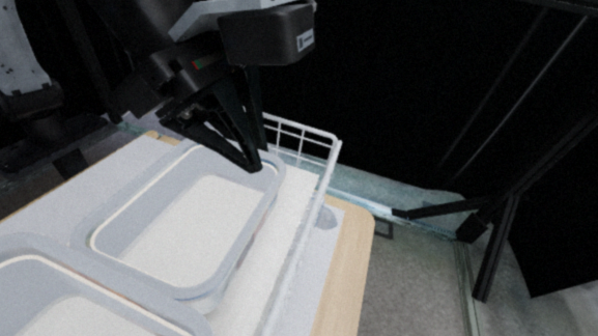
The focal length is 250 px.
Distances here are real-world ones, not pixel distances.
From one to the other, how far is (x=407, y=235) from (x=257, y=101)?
3.913 feet

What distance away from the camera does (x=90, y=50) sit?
3.979 ft

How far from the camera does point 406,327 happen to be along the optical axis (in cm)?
88.7

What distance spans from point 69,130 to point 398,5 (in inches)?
40.83

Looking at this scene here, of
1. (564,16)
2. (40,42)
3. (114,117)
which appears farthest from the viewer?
(114,117)

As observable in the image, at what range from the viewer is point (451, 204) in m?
1.095

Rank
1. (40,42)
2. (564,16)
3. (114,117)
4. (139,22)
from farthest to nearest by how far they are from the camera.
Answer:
(114,117)
(40,42)
(564,16)
(139,22)

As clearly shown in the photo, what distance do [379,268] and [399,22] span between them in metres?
0.975

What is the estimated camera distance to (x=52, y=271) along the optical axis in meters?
0.132

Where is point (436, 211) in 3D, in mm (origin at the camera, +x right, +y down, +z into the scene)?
(629, 196, 1115)

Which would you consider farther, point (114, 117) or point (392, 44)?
point (114, 117)

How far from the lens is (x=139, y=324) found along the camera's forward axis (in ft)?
0.482

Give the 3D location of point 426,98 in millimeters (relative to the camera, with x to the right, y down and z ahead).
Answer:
(540, -296, 1032)

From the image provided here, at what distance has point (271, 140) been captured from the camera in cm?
147.5

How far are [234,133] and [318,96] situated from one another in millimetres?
1089

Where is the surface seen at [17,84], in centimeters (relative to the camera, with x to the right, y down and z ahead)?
(-45.0, -13.3, 40.0)

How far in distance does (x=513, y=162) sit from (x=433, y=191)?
16.17 inches

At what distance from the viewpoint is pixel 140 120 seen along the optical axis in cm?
158.9

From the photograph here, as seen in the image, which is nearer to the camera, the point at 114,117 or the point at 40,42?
the point at 40,42

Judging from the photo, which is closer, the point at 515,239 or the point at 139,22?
the point at 139,22

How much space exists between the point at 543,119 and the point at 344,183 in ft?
2.903

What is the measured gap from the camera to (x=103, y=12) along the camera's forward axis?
5.81 inches

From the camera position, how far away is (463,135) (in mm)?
1129
